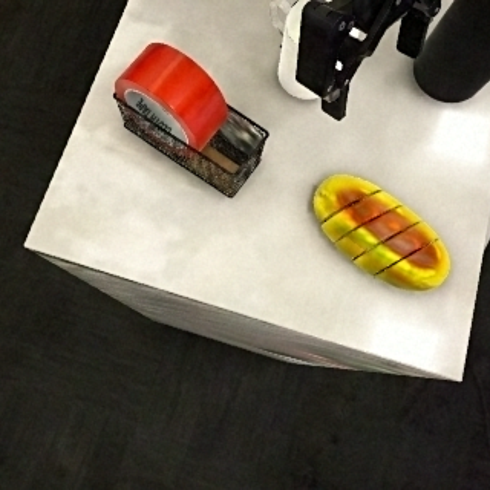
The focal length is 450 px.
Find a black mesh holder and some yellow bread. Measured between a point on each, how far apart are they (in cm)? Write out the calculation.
Black mesh holder: pixel (250, 163), depth ≈ 44.7 cm
Yellow bread: pixel (357, 225), depth ≈ 44.3 cm
Difference in the image plane ≈ 12.3 cm
Depth difference = 44.7 - 44.3 = 0.4 cm
Total distance = √(difference in the image plane² + depth difference²) = √(12.3² + 0.4²) = 12.3 cm
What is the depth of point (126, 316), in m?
1.49
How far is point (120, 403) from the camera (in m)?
1.42
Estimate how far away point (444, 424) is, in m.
1.43
